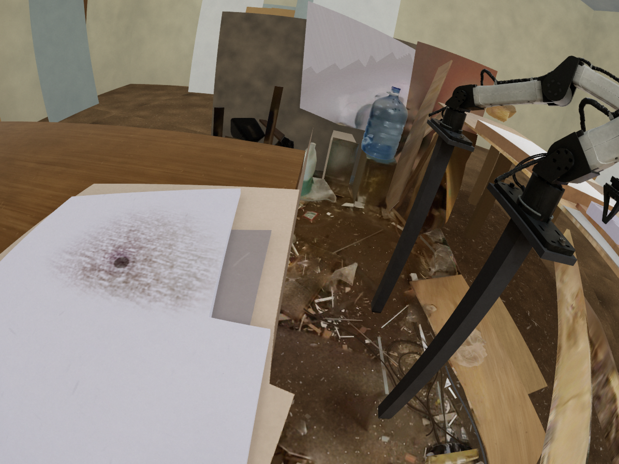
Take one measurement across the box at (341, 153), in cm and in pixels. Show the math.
Actual size ~ 40.8 cm
Edge pixels: (332, 190), (347, 132)
Size in the image = sqrt((347 - 332)**2 + (190 - 132)**2) = 60 px
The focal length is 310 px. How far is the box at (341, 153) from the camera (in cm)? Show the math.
Distance from the camera = focal length * actual size / size in the image = 310 * 40.8 / 60 = 210.8 cm
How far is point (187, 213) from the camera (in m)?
0.202
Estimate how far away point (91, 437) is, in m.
0.078
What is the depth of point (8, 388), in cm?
7.7
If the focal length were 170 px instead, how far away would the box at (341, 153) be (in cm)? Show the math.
Distance from the camera = focal length * actual size / size in the image = 170 * 40.8 / 60 = 115.6 cm
